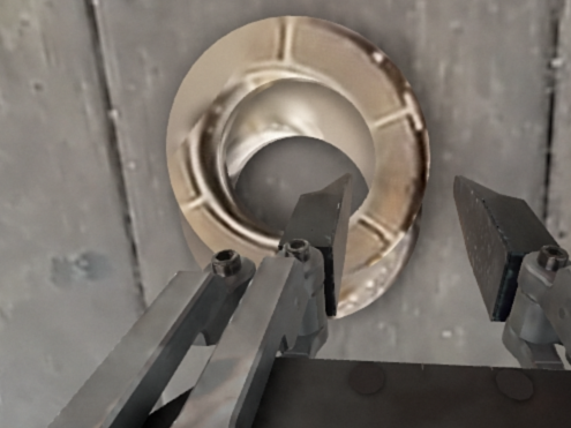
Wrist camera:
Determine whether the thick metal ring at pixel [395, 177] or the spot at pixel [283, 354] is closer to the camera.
The spot at pixel [283, 354].

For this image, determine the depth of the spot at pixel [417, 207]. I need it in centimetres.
13.5 centimetres.

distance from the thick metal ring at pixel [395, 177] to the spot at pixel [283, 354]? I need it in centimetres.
8.7 centimetres.

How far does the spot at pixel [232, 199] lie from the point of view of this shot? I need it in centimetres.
15.5 centimetres.

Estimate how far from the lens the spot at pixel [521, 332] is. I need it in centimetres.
6.5 centimetres.

